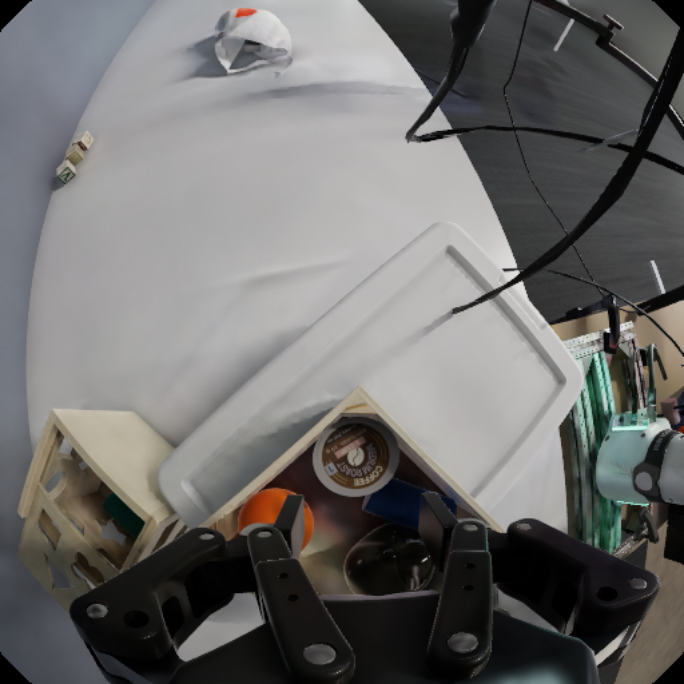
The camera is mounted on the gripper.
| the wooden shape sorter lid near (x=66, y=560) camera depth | 17 centimetres |
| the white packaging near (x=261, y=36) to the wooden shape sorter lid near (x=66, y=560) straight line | 84 centimetres |
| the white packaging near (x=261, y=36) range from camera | 40 centimetres |
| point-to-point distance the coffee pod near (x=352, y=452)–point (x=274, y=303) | 23 centimetres |
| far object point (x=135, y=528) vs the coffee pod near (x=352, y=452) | point (x=135, y=528) |
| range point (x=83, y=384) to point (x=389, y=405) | 40 centimetres |
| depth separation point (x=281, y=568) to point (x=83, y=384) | 27 centimetres |
